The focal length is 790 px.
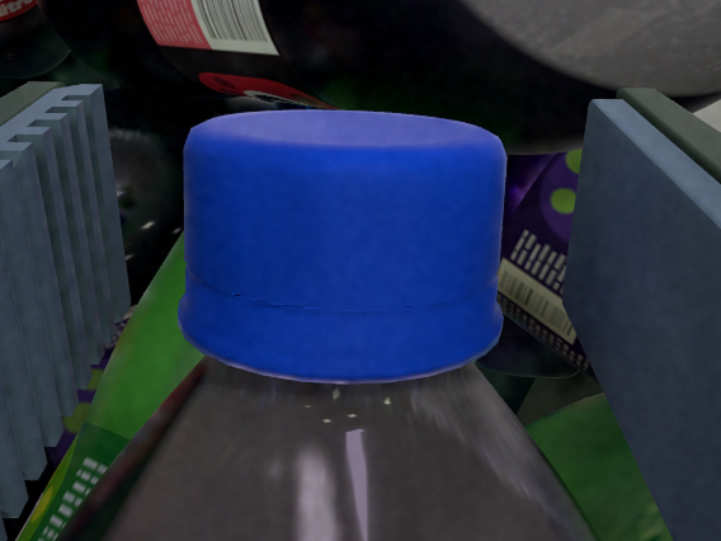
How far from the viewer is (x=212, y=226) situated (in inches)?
2.57

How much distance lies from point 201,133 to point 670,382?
4.2cm

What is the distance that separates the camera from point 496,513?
7.0 cm

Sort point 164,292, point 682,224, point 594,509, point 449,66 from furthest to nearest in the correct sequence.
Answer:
point 164,292
point 449,66
point 594,509
point 682,224

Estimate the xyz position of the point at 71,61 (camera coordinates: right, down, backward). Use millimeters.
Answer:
(-180, -130, -492)

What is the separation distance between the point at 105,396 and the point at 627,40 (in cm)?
15.0

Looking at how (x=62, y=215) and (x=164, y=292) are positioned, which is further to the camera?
(x=164, y=292)

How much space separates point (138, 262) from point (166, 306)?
0.366 feet

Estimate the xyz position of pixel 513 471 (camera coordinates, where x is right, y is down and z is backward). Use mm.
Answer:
(14, 19, -74)

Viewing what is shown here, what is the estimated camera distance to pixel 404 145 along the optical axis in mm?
63

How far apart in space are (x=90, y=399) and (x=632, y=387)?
0.228 meters

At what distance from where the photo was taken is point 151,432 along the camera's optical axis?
3.06 inches

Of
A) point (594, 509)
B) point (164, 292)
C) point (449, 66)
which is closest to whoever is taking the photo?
point (594, 509)

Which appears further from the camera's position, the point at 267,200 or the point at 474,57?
the point at 474,57

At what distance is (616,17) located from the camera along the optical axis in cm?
14.7

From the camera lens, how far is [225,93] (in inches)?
11.29

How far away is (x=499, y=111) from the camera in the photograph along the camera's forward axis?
172mm

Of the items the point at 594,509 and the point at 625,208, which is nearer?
the point at 625,208

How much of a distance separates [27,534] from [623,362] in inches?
6.89

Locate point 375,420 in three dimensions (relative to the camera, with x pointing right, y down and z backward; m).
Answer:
(0.001, 0.013, -0.068)

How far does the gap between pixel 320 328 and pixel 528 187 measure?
21.3 cm

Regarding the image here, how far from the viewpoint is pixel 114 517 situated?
2.89 inches

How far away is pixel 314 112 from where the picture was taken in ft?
0.271
